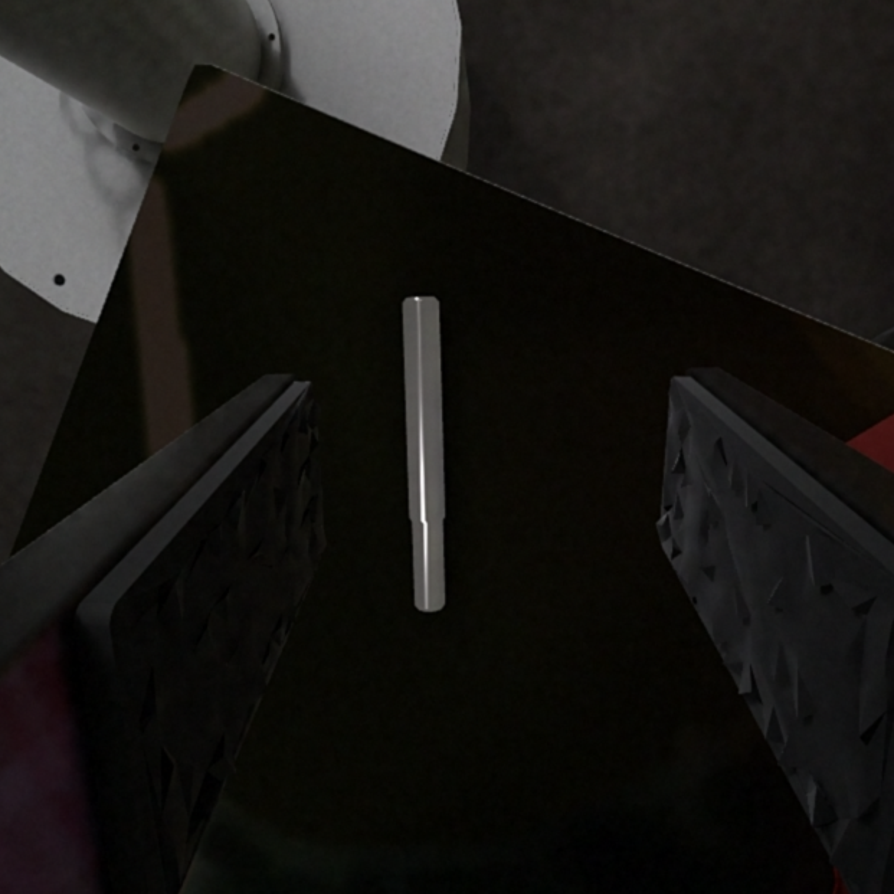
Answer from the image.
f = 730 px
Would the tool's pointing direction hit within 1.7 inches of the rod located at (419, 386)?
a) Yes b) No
a
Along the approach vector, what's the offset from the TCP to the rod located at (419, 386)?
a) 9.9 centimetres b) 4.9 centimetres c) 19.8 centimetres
a
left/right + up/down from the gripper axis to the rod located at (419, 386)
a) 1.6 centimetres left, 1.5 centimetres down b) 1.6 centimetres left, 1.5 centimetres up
a
